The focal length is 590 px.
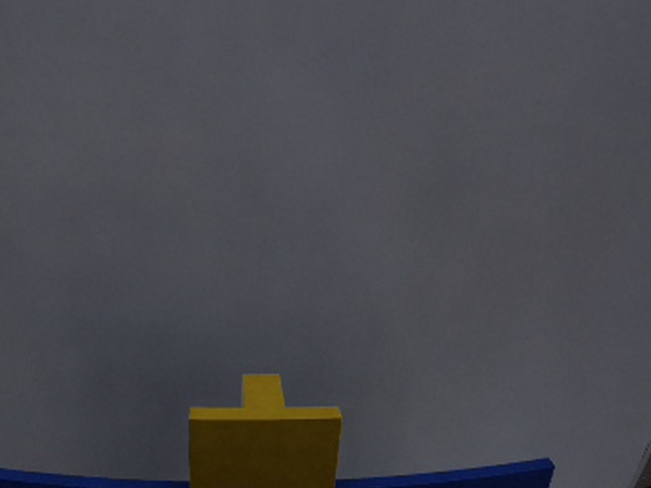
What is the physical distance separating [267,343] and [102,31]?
14.0cm

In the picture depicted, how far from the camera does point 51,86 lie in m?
0.186

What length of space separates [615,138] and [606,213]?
1.35 inches

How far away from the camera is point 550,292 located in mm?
262

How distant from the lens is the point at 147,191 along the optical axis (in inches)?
8.20

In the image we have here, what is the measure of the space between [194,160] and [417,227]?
0.302ft

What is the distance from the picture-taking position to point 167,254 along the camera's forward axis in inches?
8.63

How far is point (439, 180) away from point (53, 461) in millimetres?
217

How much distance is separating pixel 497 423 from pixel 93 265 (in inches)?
8.33

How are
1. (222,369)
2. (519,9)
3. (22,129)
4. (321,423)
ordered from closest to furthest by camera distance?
(321,423) → (22,129) → (519,9) → (222,369)

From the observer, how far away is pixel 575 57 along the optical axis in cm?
22.2

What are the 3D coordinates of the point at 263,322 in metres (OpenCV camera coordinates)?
(-0.025, 0.032, 0.238)

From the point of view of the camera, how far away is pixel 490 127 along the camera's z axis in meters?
0.226

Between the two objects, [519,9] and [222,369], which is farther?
[222,369]

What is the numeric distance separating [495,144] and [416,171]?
0.117ft

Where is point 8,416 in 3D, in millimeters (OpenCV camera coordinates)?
(-142, 81, 233)

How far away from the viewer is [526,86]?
0.222 m

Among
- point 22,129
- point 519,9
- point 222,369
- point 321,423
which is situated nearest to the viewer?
point 321,423

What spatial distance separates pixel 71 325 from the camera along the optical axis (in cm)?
22.2

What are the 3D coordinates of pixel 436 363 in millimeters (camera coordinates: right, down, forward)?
(51, 54, 264)

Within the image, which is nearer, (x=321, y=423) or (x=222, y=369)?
(x=321, y=423)

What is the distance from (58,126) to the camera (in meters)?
0.192

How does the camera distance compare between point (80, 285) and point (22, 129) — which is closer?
point (22, 129)
